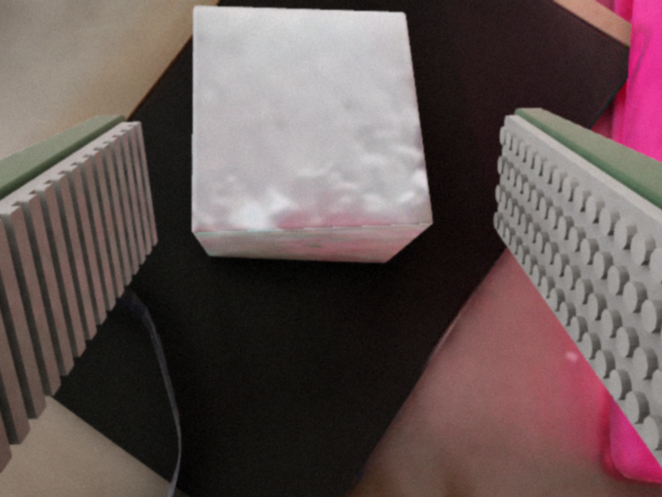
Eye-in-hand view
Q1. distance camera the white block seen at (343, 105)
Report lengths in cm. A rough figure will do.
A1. Around 14 centimeters.

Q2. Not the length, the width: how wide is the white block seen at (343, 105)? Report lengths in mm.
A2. Around 48 millimeters.

